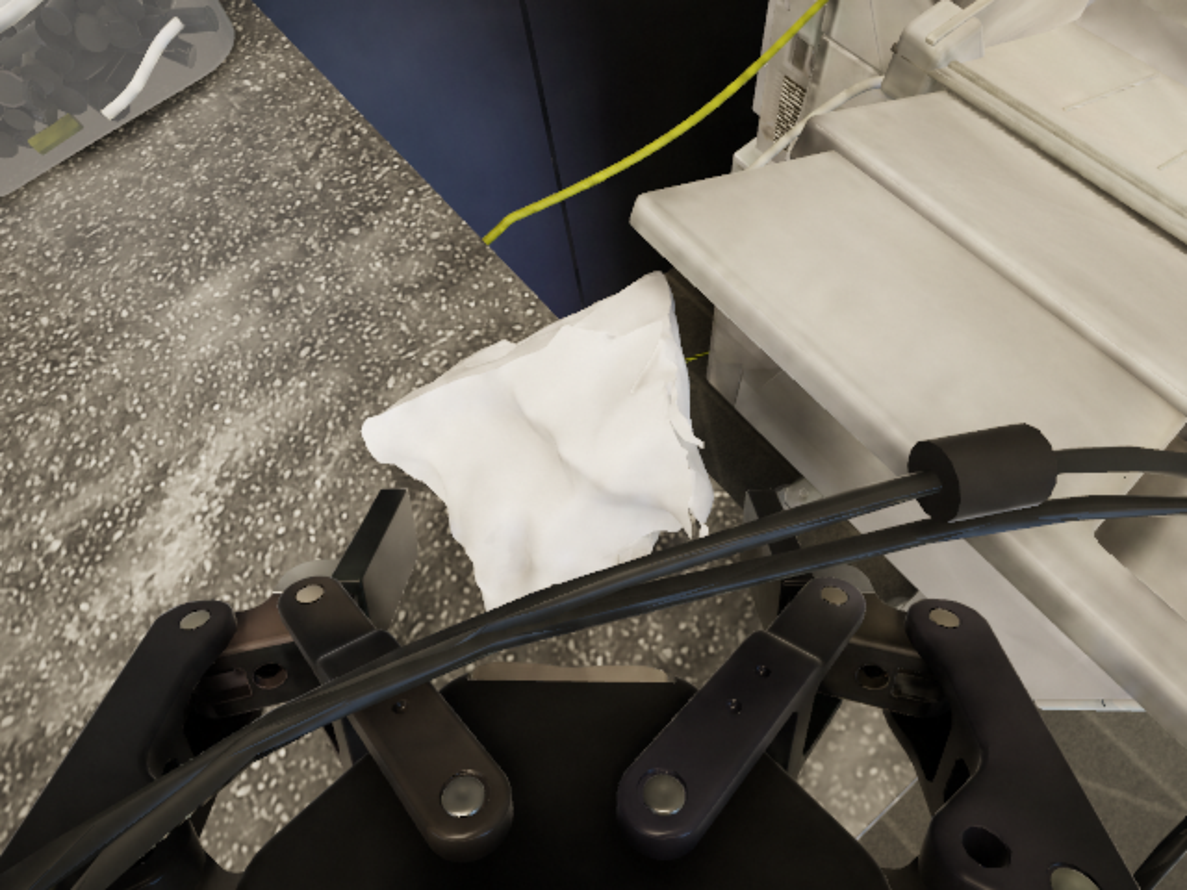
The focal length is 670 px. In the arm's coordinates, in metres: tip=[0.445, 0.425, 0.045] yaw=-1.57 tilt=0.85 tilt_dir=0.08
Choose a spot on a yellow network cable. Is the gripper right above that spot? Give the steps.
Yellow network cable: at (733, 89)
Going straight down, the gripper lands at: (590, 520)
Offset right in the image ≈ 0.080 m
Offset up in the image ≈ 0.315 m
Image right, in the arm's axes = (cos(yaw), sin(yaw)) = (cos(-1.57), sin(-1.57)) = (0.001, -1.000)
Image up, in the arm's axes = (-sin(yaw), cos(yaw)) = (1.000, 0.001)
Move = offset right * image right + offset up * image up = 0.080 * (0.001, -1.000) + 0.315 * (1.000, 0.001) = (0.315, -0.080) m
Goal = tip + move = (0.445, 0.425) + (0.315, -0.080) = (0.760, 0.345) m
Length of the move = sqrt(0.315^2 + (-0.080)^2) = 0.325 m
Lined up (within 0.02 m)? 0.325 >= 0.02, so no
